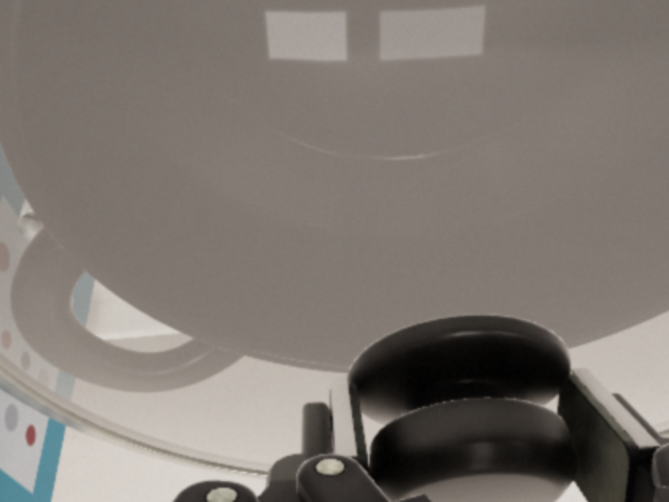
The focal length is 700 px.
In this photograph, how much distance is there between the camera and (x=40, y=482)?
1.078 ft

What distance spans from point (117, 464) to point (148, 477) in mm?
27

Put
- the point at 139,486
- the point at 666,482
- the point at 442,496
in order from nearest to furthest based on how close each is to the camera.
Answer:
1. the point at 666,482
2. the point at 442,496
3. the point at 139,486

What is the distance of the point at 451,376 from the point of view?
0.497 ft

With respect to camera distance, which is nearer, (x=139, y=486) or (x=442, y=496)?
(x=442, y=496)

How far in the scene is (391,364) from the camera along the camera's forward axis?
0.152 metres

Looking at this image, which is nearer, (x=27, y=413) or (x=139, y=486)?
(x=27, y=413)

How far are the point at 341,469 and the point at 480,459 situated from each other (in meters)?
0.031

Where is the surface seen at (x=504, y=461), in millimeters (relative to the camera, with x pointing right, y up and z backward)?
(33, -41, -135)

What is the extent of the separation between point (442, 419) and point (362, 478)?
0.028 meters

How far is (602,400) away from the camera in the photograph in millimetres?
149

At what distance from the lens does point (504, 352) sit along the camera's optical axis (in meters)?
0.149

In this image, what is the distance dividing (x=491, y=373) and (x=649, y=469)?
36 mm

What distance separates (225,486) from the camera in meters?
0.117

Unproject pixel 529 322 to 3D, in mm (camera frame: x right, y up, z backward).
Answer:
(42, -15, -149)

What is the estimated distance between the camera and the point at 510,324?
0.483 feet

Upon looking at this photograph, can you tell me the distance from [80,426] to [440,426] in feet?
0.445

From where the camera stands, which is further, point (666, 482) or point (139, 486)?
point (139, 486)

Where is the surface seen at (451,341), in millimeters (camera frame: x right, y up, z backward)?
(25, -19, -146)

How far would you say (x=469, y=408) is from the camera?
0.139 metres

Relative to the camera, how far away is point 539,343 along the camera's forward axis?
149 mm

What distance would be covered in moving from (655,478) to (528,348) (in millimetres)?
37

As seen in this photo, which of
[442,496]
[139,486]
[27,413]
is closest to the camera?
[442,496]
